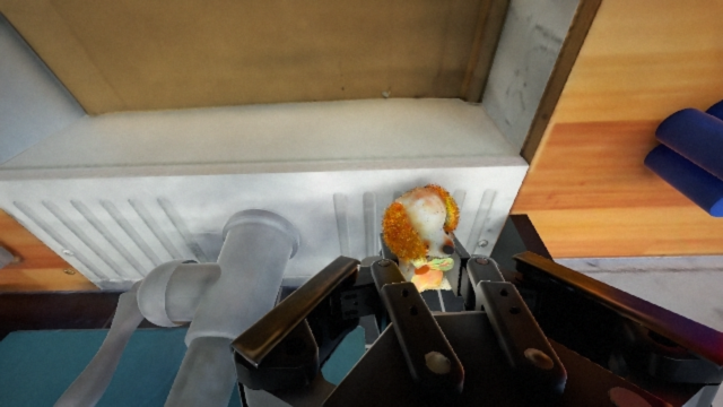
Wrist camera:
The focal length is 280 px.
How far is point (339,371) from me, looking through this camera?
It's about 15.5 centimeters away.
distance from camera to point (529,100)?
Estimated at 15.6 centimeters.
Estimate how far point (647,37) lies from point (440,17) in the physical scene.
I'd say 11.3 centimeters.
